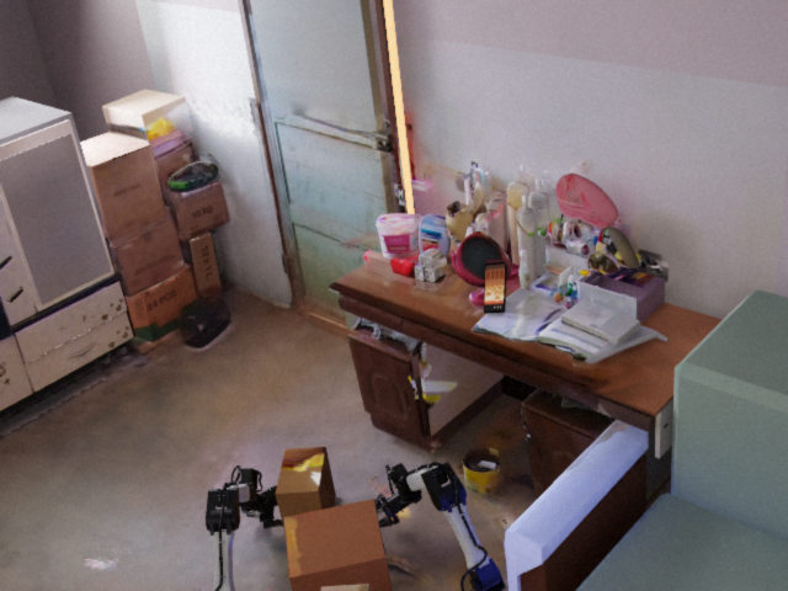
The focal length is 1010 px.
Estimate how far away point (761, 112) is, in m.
2.77
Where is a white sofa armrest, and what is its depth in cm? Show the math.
Position in the image: (541, 531)
Endpoints: (550, 486), (584, 517)
Apparent size = sqrt((584 - 550)^2 + (517 - 486)^2) = 46 px
True size ≈ 12.0 cm
Depth = focal length * true size / apparent size = 1010 * 12.0 / 46 = 263.5 cm
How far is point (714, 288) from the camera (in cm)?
312.8
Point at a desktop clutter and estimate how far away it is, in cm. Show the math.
Position in the image: (580, 281)
Endpoints: (519, 255), (664, 282)
Apparent size = sqrt((664 - 519)^2 + (282 - 255)^2) = 147 px
True size ≈ 46.3 cm
Depth = focal length * true size / apparent size = 1010 * 46.3 / 147 = 318.1 cm
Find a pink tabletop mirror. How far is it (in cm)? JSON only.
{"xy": [466, 255], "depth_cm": 328.9}
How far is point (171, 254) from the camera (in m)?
4.53
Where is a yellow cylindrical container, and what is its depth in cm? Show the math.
Position in the image: (489, 469)
Endpoints: (483, 447), (483, 493)
Apparent size = 493 - 447 = 46 px
True size ≈ 17.0 cm
Depth = focal length * true size / apparent size = 1010 * 17.0 / 46 = 373.3 cm
